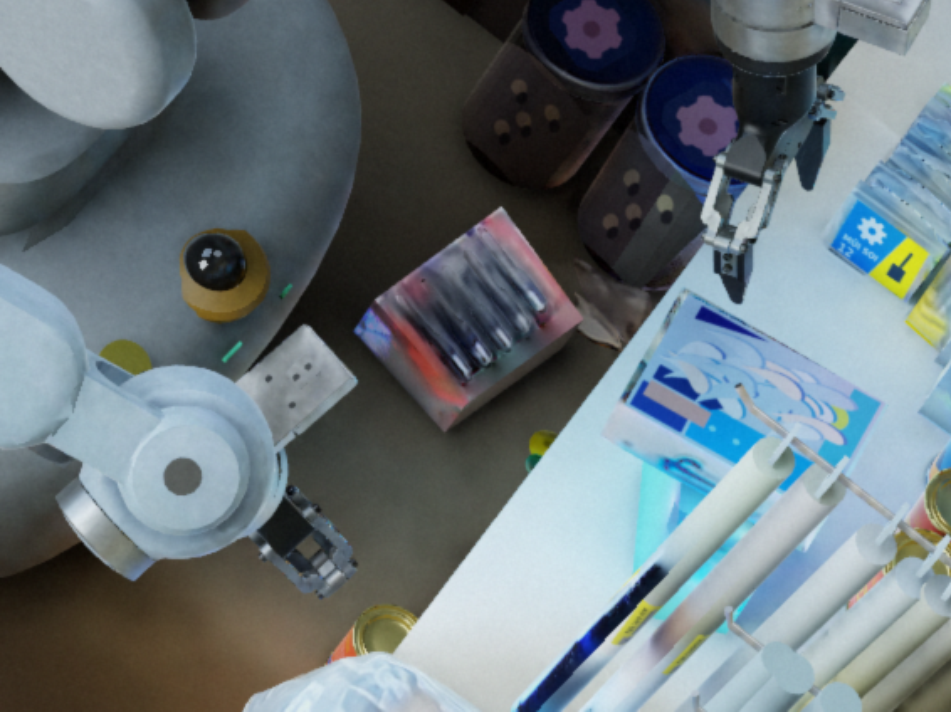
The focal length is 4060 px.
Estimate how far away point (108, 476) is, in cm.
197.0
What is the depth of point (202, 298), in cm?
266.3
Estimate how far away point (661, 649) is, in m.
2.192
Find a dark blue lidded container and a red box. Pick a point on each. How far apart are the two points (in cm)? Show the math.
Dark blue lidded container: at (531, 145), depth ≈ 306.6 cm
Red box: at (436, 324), depth ≈ 297.1 cm
Difference in the image plane ≈ 14.6 cm
Depth difference = 306.6 − 297.1 = 9.5 cm
Straight-line distance = √(difference in the image plane² + depth difference²) = √(14.6² + 9.5²) = 17.4 cm
